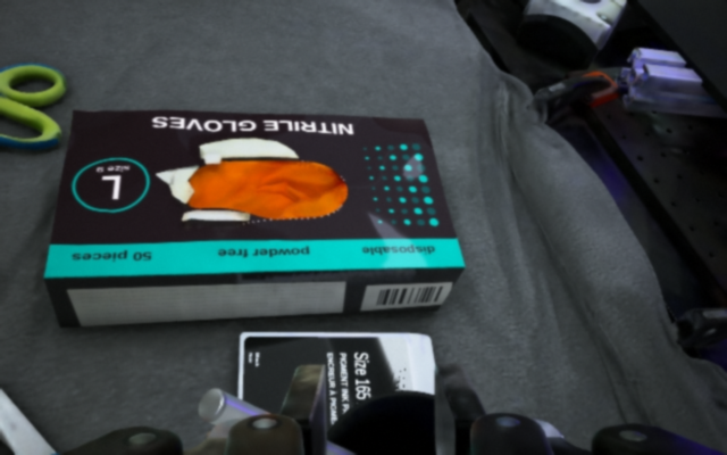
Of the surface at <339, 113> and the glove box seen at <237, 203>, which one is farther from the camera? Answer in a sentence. Between the glove box seen at <237, 203> and the surface at <339, 113>, the object deeper in the scene is the surface at <339, 113>.
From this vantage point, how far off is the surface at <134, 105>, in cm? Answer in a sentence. The depth of the surface at <134, 105> is 50.3 centimeters.
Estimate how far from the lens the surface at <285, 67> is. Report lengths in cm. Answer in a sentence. The scene depth at the surface at <285, 67> is 56.0 centimeters.
